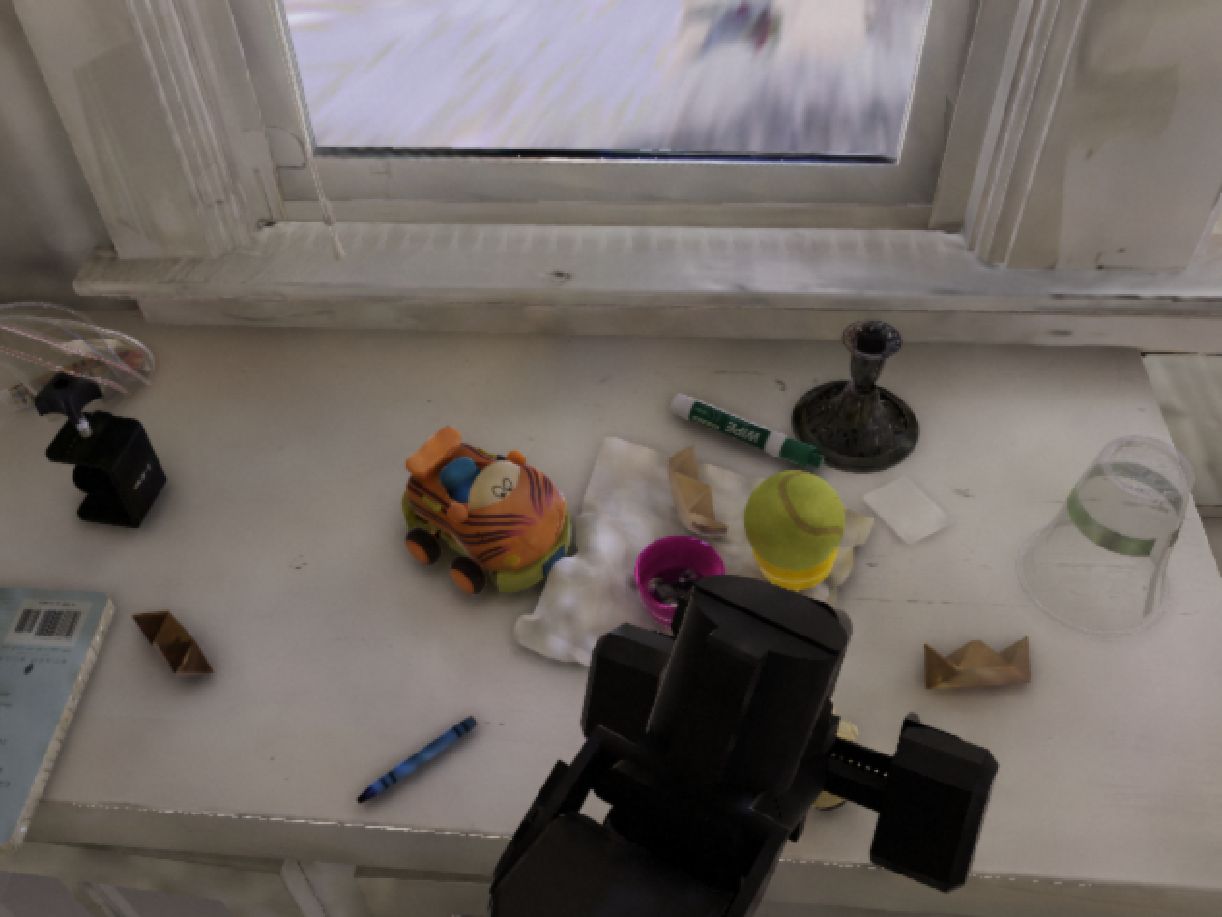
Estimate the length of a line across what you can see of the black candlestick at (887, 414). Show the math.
Physical size ≈ 7.6 cm
Opposite edges: (836, 381), (918, 435)
Size in the image = sqrt((918 - 836)^2 + (435 - 381)^2) = 98 px
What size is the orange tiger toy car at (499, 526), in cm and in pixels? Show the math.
Physical size ≈ 12.3 cm
Opposite edges: (404, 464), (554, 562)
Size in the image = sqrt((554 - 404)^2 + (562 - 464)^2) = 179 px
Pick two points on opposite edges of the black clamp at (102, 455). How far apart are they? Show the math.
Physical size ≈ 12.7 cm
Opposite edges: (58, 372), (139, 525)
Size in the image = sqrt((139 - 58)^2 + (525 - 372)^2) = 173 px
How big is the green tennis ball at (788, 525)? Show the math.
Physical size ≈ 6.1 cm
Opposite edges: (759, 555), (829, 485)
Size in the image = sqrt((829 - 759)^2 + (555 - 485)^2) = 99 px
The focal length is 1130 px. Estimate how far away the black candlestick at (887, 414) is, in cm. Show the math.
Distance = focal length * physical size / size in the image = 1130 * 7.6 / 98 = 87.6 cm
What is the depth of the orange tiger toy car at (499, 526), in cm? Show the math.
Distance = focal length * physical size / size in the image = 1130 * 12.3 / 179 = 77.6 cm
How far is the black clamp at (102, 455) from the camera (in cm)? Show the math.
Distance = focal length * physical size / size in the image = 1130 * 12.7 / 173 = 83.0 cm
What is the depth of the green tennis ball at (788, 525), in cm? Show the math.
Distance = focal length * physical size / size in the image = 1130 * 6.1 / 99 = 69.6 cm
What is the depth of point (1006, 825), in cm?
64.3
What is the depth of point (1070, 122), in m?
0.768
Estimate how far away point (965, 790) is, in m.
0.463
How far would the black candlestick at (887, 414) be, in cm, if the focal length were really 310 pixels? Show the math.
Distance = focal length * physical size / size in the image = 310 * 7.6 / 98 = 24.0 cm
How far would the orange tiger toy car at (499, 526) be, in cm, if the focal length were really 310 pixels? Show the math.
Distance = focal length * physical size / size in the image = 310 * 12.3 / 179 = 21.3 cm
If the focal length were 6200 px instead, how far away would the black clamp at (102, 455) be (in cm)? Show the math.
Distance = focal length * physical size / size in the image = 6200 * 12.7 / 173 = 455.1 cm
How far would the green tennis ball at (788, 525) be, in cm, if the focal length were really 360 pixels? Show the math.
Distance = focal length * physical size / size in the image = 360 * 6.1 / 99 = 22.2 cm
